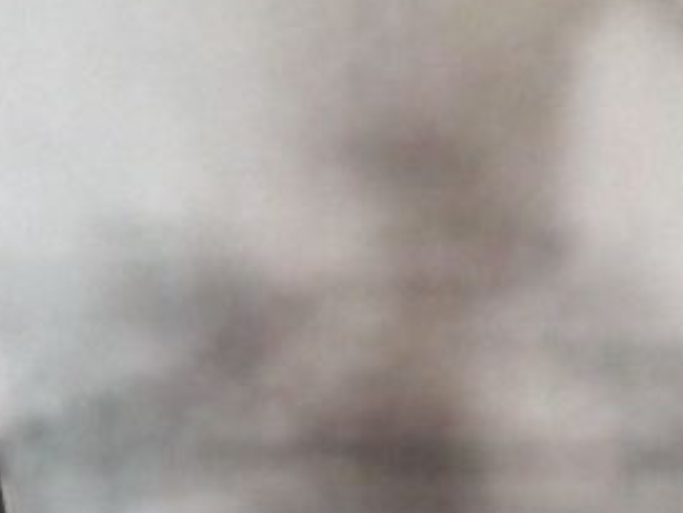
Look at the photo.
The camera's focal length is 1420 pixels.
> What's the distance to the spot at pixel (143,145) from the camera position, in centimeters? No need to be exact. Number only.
10
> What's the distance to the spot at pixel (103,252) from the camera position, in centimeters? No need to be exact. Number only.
10
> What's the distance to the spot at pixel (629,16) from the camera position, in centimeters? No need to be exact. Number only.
9
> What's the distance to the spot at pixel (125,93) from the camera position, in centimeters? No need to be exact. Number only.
10
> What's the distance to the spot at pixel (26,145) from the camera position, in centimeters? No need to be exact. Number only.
10
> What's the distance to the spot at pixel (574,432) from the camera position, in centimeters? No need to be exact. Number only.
11
